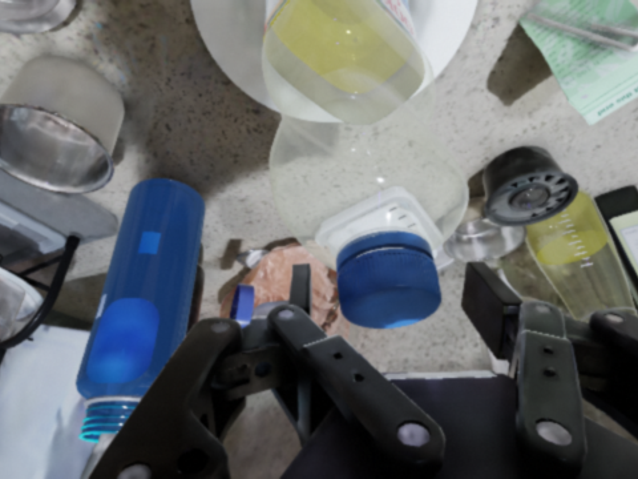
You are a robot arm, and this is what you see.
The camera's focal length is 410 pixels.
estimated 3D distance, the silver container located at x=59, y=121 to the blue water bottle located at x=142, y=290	8 inches
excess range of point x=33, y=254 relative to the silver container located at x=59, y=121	7 inches
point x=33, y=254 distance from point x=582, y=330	27 inches
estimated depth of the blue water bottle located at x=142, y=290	16 inches
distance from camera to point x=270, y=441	28 inches
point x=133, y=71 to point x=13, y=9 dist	4 inches
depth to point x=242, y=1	13 inches
